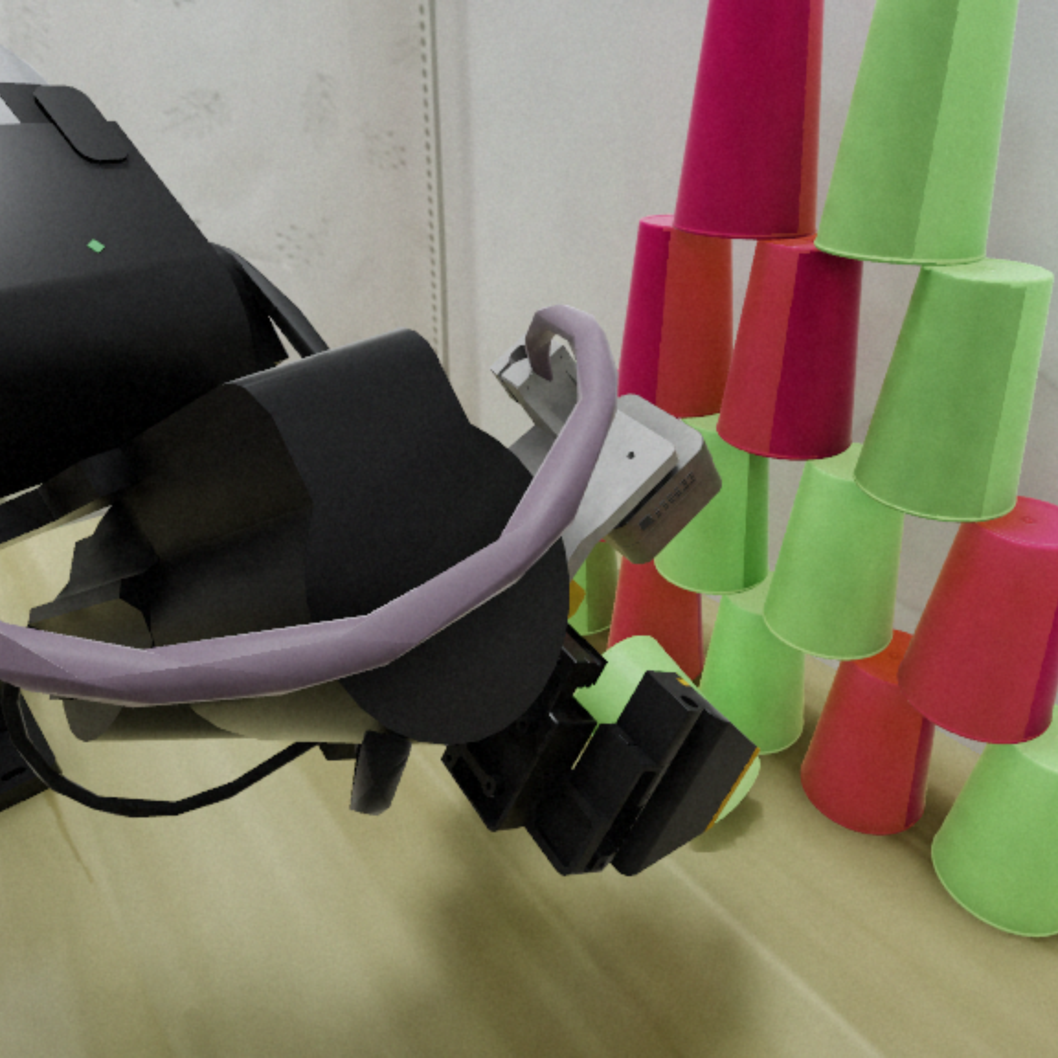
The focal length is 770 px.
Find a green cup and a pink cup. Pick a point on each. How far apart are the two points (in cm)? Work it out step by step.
Green cup: at (886, 166), depth ≈ 25.4 cm
Pink cup: at (785, 399), depth ≈ 31.5 cm
Gap across the image ≈ 6.9 cm
Depth gap = 31.5 − 25.4 = 6.1 cm
Total distance = √(gap across the image² + depth gap²) = √(6.9² + 6.1²) = 9.2 cm
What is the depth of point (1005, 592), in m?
0.277
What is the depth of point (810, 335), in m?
0.304
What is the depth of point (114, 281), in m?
0.164
